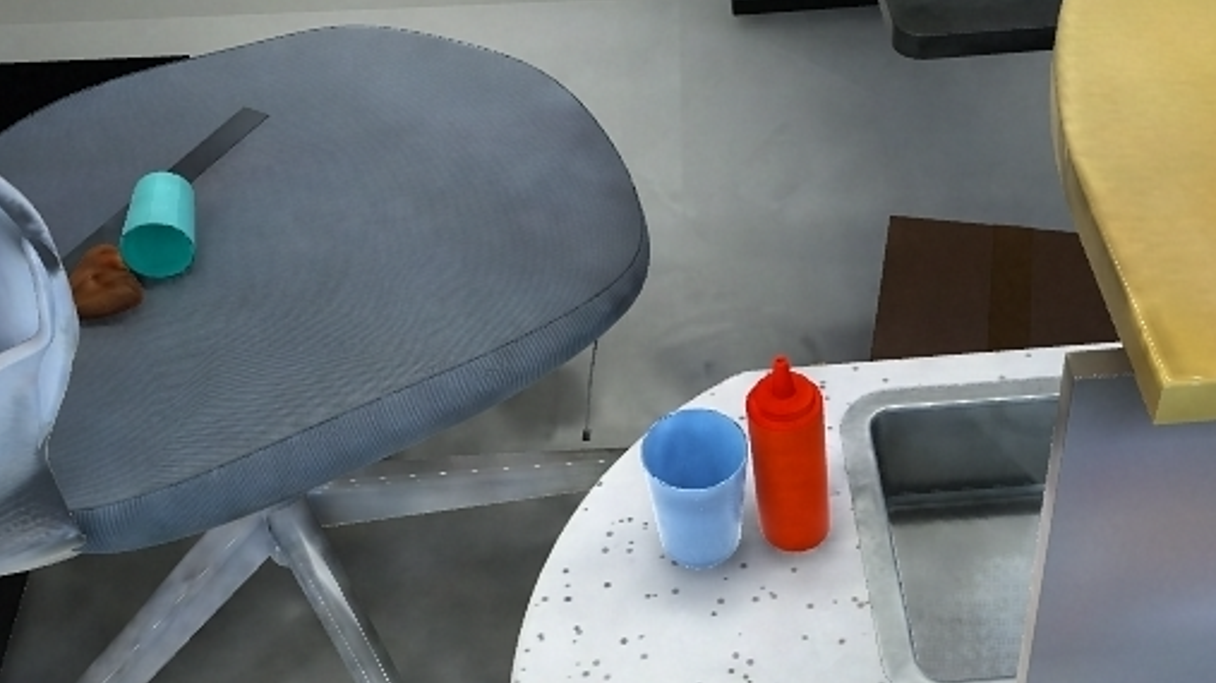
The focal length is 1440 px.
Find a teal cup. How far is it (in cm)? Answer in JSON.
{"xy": [154, 200], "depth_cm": 99.5}
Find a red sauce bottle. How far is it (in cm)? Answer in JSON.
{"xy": [795, 499], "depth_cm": 65.9}
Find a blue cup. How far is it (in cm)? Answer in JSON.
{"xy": [679, 478], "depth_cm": 69.1}
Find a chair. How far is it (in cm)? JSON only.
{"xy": [483, 221], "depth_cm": 102.8}
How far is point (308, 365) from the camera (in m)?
0.934
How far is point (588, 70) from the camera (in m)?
1.948
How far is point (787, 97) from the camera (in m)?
1.892
